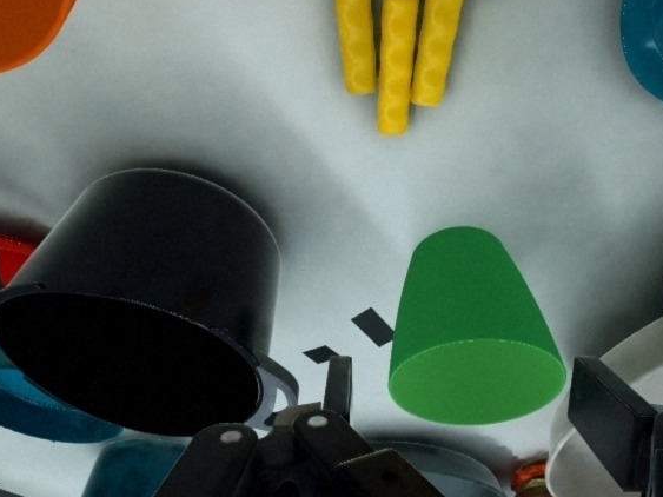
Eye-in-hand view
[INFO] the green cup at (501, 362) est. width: 0.070 m
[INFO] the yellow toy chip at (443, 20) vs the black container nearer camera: the yellow toy chip
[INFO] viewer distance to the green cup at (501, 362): 0.272 m
